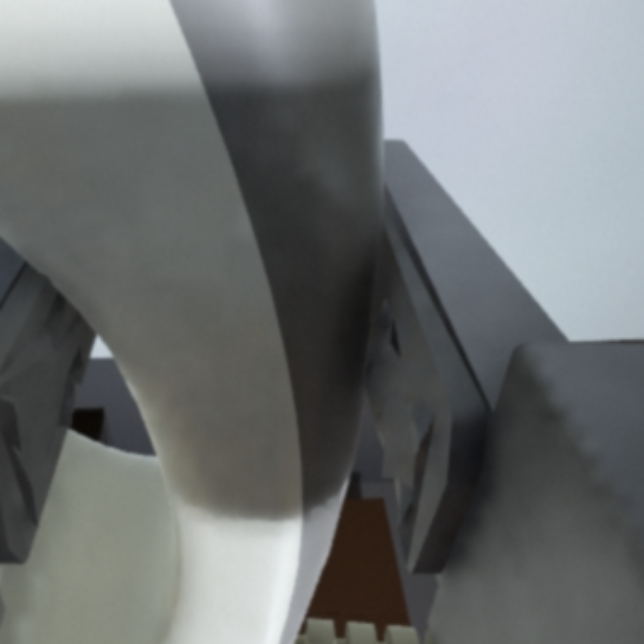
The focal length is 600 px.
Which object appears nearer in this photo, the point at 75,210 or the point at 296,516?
the point at 75,210

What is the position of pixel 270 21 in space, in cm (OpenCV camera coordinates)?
(-0.3, -1.7, 3.1)

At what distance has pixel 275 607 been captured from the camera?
0.240 ft

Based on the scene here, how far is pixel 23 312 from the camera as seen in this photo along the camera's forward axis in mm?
37

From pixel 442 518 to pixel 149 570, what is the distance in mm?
66

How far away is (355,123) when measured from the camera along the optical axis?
3.8 centimetres

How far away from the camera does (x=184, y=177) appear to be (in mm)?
36

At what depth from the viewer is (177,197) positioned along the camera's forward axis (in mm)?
36

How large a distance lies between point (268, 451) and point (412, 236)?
0.02m

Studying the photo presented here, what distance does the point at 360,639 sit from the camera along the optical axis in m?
0.12

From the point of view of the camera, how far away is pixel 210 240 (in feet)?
0.13

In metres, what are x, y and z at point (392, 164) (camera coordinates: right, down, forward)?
(0.007, -0.016, 0.060)

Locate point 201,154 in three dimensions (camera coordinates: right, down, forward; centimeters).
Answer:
(-0.7, -1.0, 3.5)

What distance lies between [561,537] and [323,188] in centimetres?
2.3

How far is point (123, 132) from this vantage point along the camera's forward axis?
0.106 ft

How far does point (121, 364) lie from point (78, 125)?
2.3 cm

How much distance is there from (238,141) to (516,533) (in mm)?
25

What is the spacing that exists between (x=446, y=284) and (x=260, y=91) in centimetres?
1.9

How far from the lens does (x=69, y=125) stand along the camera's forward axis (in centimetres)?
3.1
